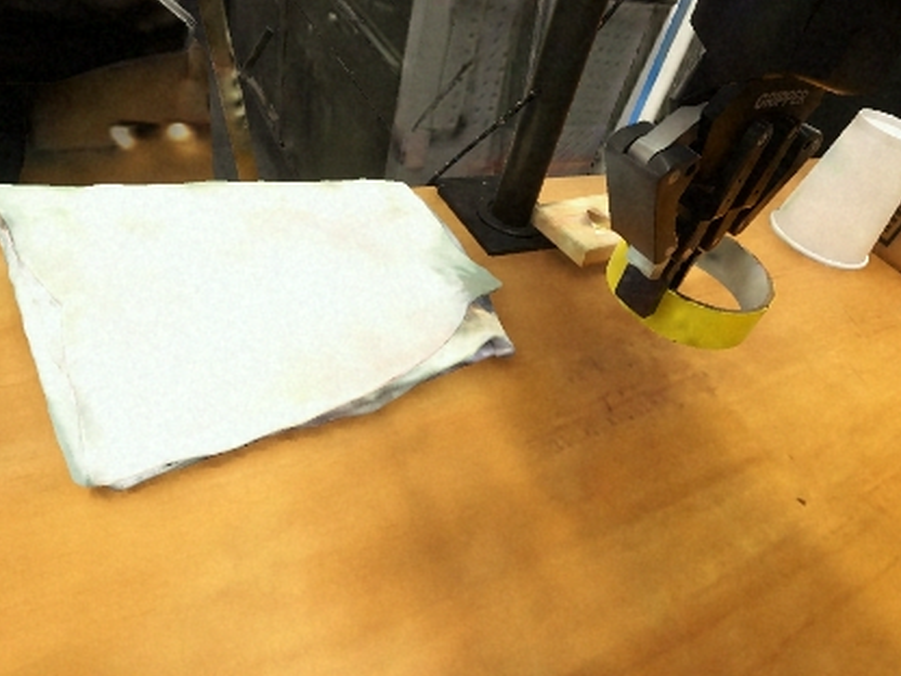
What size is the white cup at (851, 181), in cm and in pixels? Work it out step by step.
Actual span ≈ 13.1 cm
Edges: (807, 257), (890, 115)
Apparent span = √((890 − 807)² + (257 − 115)²) = 164 px
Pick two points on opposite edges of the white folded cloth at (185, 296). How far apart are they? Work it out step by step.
Actual span ≈ 21.0 cm
Edges: (30, 345), (441, 218)
Apparent span = √((441 − 30)² + (345 − 218)²) = 430 px
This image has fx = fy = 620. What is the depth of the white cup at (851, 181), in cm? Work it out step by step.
Depth = focal length × actual span / apparent span = 620 × 13.1 / 164 = 49.5 cm
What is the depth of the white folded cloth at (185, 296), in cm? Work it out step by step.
Depth = focal length × actual span / apparent span = 620 × 21.0 / 430 = 30.3 cm
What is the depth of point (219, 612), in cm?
20.4
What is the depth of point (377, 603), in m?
0.22
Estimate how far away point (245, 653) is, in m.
0.20
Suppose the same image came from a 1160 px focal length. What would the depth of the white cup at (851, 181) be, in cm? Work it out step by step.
Depth = focal length × actual span / apparent span = 1160 × 13.1 / 164 = 92.7 cm
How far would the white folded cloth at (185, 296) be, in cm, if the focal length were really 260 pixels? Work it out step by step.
Depth = focal length × actual span / apparent span = 260 × 21.0 / 430 = 12.7 cm
